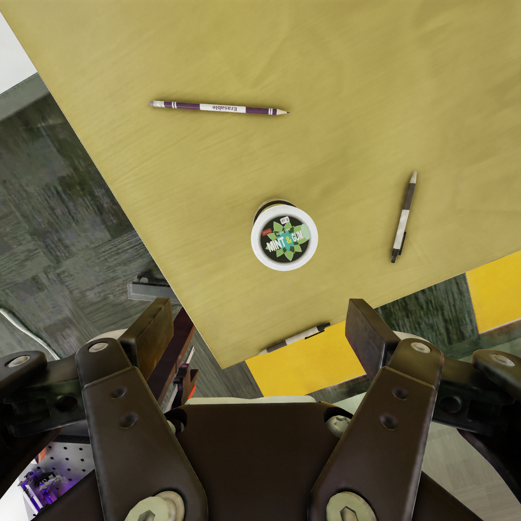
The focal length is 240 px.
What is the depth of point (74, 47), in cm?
31.1
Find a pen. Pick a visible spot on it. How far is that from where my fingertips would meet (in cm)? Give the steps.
Where the fingertips would meet: pixel (259, 305), depth: about 13.4 cm
Pen: pixel (402, 220), depth: about 36.5 cm
Forward = object depth - fingertip depth = 36.5 - 13.4 = 23.1 cm
Right of the fingertips: about 21.8 cm
Down from the fingertips: about -8.7 cm
Straight-line distance = sqrt(forward^2 + right^2 + down^2) = sqrt(23.1^2 + 21.8^2 + (-8.7)^2) = 32.9 cm
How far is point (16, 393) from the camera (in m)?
0.064
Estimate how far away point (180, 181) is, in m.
0.358
